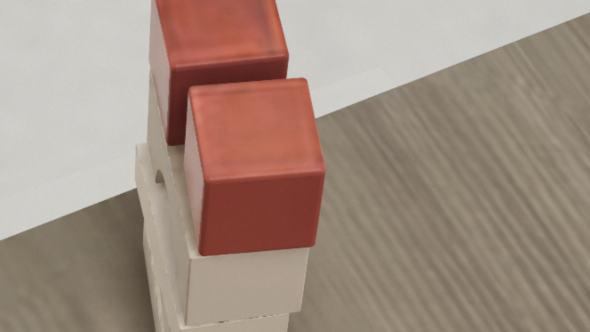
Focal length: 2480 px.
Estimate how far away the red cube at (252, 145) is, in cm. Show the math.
Physical size ≈ 4.1 cm
Endpoints: (247, 82), (262, 250)
Size in pixels = √((262 - 247)² + (250 - 82)²) = 169 px
Distance = focal length × physical size / size in pixels = 2480 × 4.1 / 169 = 60.2 cm
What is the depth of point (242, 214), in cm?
58.4
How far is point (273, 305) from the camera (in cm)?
62.0
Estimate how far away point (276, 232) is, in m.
0.592
